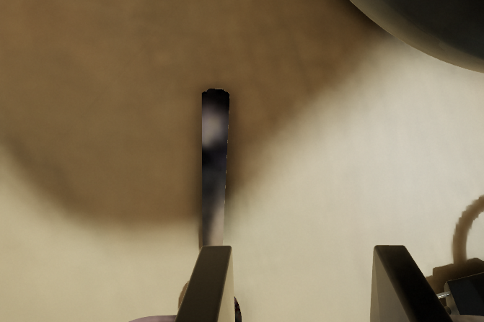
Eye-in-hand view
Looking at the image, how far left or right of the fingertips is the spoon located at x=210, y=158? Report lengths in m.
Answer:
0.038 m to the left
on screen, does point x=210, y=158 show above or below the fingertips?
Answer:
above
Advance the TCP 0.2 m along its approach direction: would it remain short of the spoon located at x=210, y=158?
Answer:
no
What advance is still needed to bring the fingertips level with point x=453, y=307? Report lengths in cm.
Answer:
approximately 11.3 cm
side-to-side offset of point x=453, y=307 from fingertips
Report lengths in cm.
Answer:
8.3 cm to the right
